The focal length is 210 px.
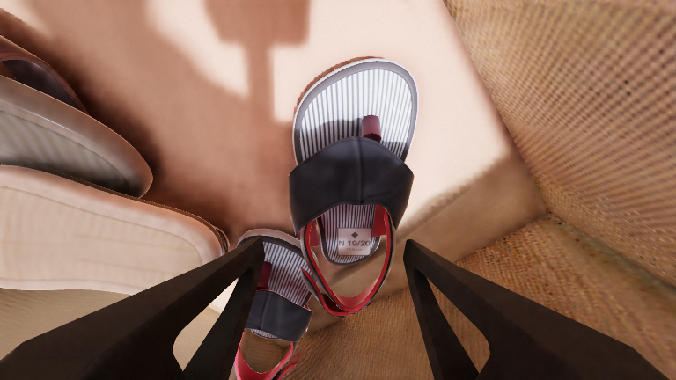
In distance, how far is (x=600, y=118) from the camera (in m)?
0.07

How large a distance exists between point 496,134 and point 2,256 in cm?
26.4

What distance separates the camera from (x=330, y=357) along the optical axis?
7.39 inches

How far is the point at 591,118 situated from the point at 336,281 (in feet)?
0.58

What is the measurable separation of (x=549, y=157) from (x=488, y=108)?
38mm

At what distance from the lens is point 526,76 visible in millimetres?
83

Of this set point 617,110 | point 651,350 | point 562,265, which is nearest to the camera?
point 617,110

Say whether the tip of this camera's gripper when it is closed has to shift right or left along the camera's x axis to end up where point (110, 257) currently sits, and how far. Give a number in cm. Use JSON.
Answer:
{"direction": "left", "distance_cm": 11.4}

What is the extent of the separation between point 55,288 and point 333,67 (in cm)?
18.3

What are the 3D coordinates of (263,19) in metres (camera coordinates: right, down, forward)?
(-0.035, -0.080, 0.098)

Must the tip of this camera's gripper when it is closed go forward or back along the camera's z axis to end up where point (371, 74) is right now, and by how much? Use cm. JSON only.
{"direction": "back", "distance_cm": 1.9}

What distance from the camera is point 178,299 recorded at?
5.5 cm

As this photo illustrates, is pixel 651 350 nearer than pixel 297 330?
Yes

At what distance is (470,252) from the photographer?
167mm

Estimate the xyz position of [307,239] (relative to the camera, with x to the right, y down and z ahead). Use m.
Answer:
(-0.015, 0.025, 0.103)

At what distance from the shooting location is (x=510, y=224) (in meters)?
0.15

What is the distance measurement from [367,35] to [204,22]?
77 mm

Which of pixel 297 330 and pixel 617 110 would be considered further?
pixel 297 330

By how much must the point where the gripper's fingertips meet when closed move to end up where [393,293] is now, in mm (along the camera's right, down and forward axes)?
(53, 63, 75)

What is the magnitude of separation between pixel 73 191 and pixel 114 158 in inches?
0.82

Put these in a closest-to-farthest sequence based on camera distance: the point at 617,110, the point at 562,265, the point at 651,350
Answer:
1. the point at 617,110
2. the point at 651,350
3. the point at 562,265

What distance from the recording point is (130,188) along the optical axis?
0.405 ft

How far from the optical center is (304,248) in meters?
0.11

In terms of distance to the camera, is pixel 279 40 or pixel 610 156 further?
pixel 279 40

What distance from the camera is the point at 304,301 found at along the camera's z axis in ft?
0.59

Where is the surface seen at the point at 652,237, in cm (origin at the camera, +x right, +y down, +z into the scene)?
(12.6, 1.9, 8.4)

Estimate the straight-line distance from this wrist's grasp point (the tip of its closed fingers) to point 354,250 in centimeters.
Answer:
4.0
